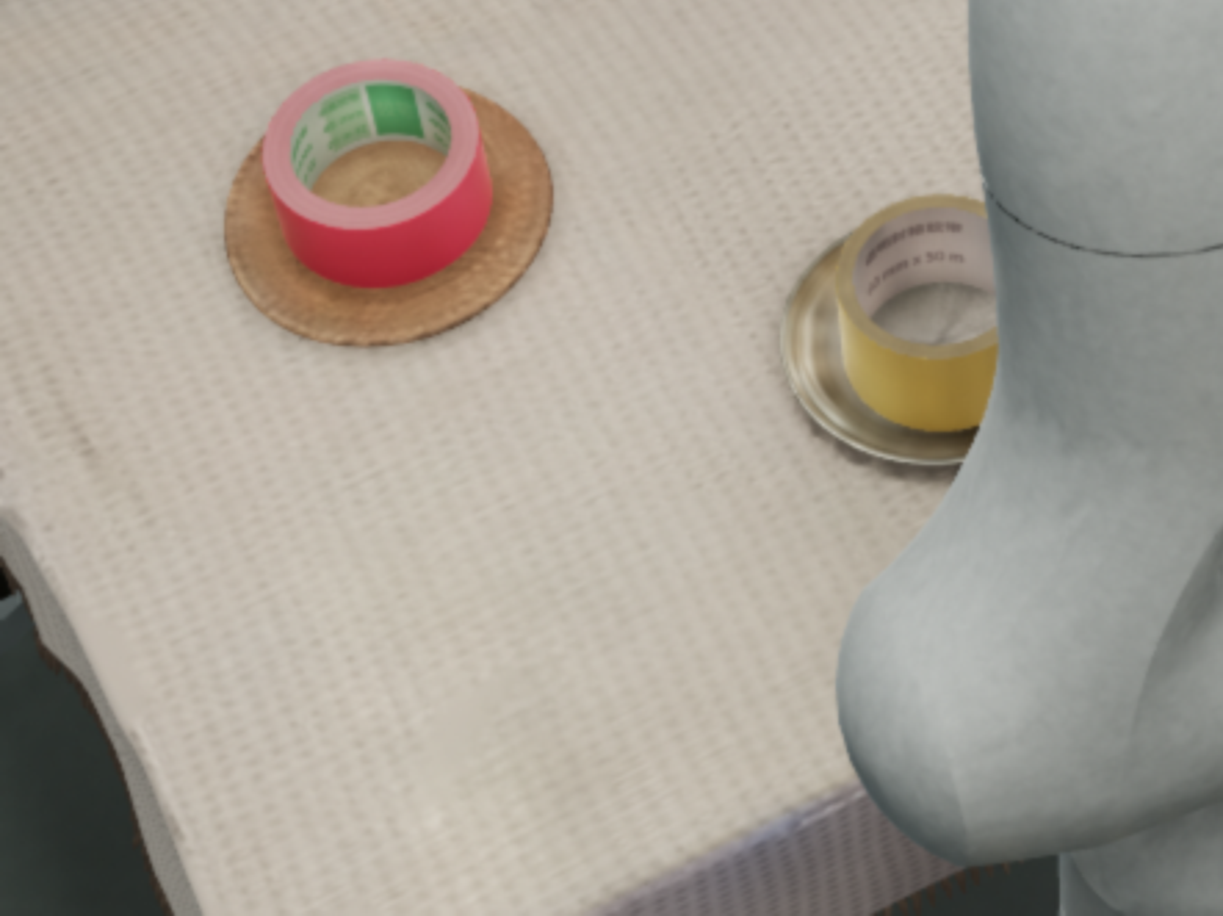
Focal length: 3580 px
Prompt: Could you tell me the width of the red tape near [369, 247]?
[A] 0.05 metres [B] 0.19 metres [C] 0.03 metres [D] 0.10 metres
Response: D

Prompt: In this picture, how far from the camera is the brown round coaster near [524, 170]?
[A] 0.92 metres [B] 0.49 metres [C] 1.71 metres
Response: C

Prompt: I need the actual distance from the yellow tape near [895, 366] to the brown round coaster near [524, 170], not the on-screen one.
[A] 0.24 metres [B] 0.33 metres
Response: A

